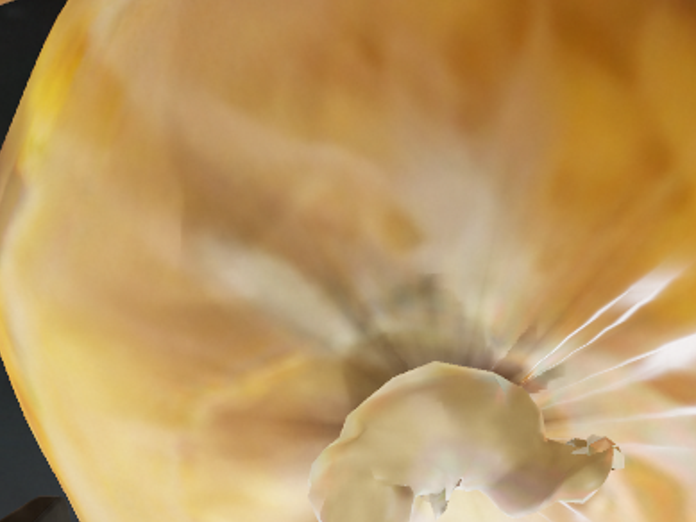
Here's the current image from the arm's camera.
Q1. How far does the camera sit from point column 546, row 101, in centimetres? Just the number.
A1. 13.5

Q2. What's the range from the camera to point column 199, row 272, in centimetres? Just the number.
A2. 14.0

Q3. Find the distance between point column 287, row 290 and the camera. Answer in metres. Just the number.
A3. 0.137

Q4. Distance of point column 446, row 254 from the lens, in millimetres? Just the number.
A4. 134

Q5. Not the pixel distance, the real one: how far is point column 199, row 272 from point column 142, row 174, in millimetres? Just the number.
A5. 16

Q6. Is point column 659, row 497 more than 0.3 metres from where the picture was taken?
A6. no

